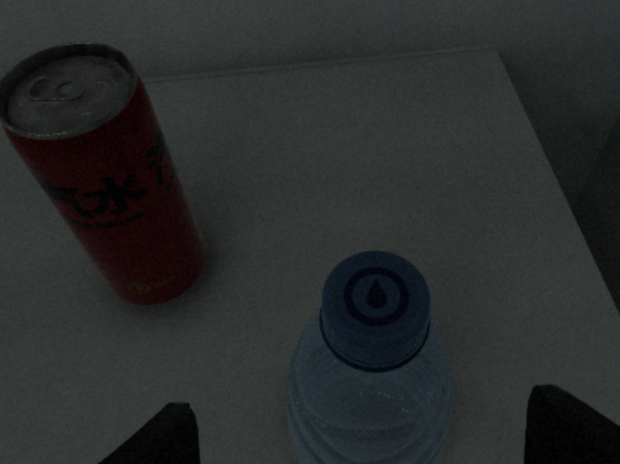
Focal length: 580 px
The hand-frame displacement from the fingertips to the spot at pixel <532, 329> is 4.1 inches to the right, 2.9 inches down and 8.2 inches forward.
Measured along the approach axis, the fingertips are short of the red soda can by 5.9 inches.
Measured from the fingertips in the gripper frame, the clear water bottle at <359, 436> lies 0.1 inches to the right, 1.7 inches down and 2.7 inches forward.
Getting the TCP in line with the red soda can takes 3.9 inches to the left and 0.7 inches up.
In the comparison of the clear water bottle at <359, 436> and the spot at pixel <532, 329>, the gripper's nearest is the clear water bottle at <359, 436>.
